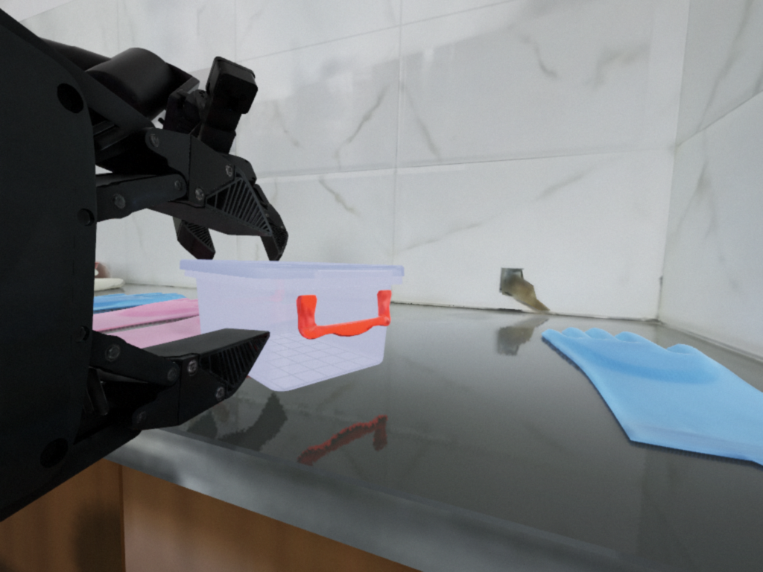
The pink glove @ (x=103, y=319) lies ahead of the gripper tips, along the gripper axis, by 23.7cm.
In tool coordinates, the vertical delta from the gripper's pointing axis to the blue glove @ (x=651, y=410) is 8.4cm down.
Relative to the gripper, the blue glove @ (x=651, y=410) is on the right.
The sideways correction needed to align the end effector with the pink glove @ (x=103, y=319) is 33.3cm to the left.
In this camera frame, the fingers aim at the pink glove @ (x=103, y=319) once they move down.
